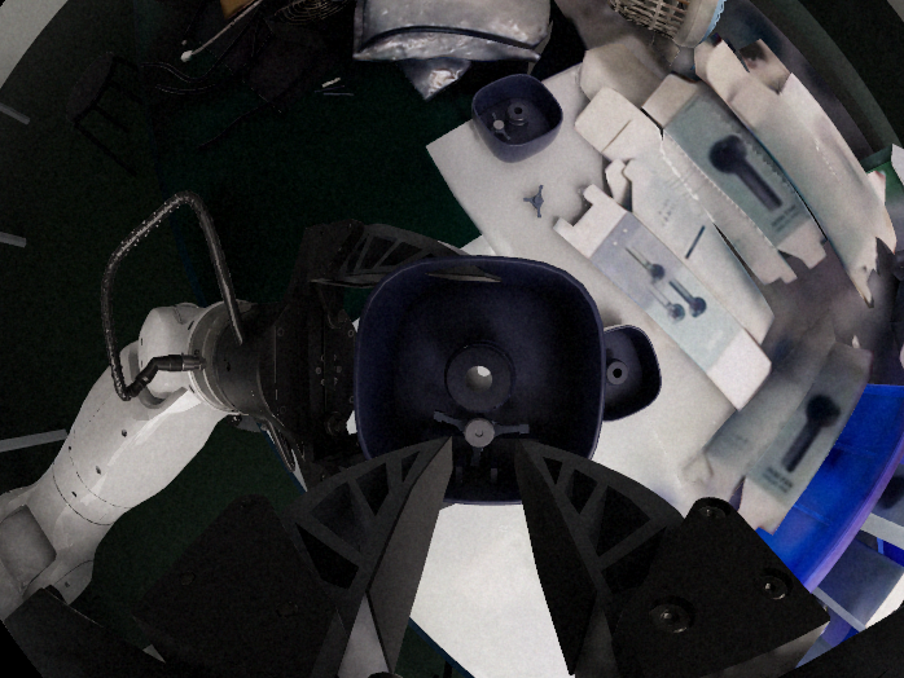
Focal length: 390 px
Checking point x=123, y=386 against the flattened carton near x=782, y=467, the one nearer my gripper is point x=123, y=386.
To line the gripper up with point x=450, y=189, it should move 1.5 in to the left and 5.4 in up.
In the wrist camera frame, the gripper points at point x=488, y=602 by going down.
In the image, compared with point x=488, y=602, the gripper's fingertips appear higher.
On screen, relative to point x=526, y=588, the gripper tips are higher.
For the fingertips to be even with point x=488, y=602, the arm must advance 8.8 in.
